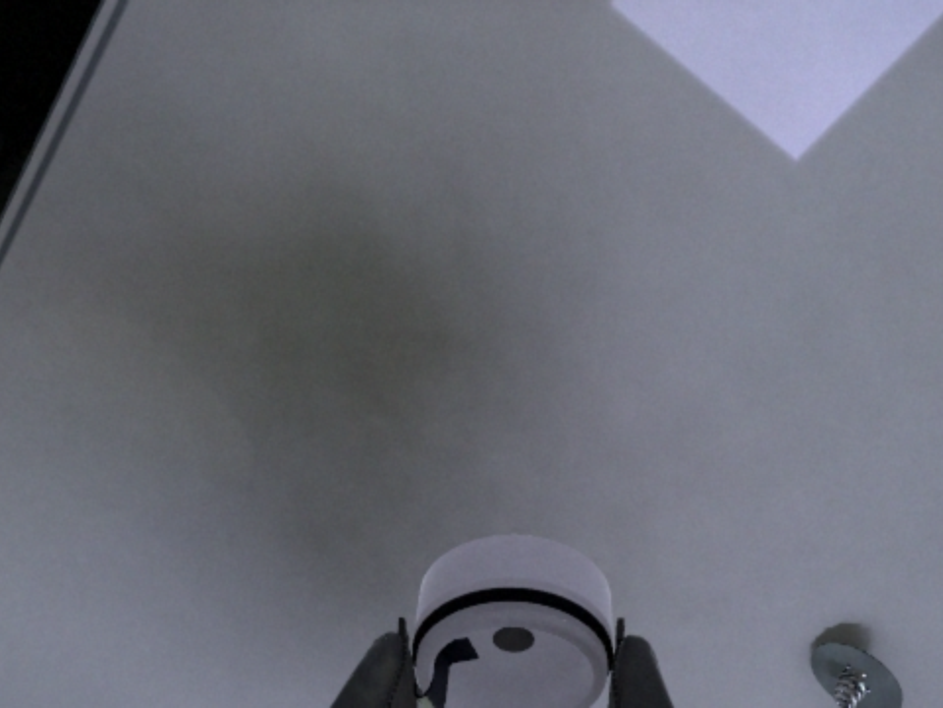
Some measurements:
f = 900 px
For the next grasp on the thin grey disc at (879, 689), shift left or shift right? right
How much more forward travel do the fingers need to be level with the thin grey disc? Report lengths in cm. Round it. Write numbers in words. six centimetres
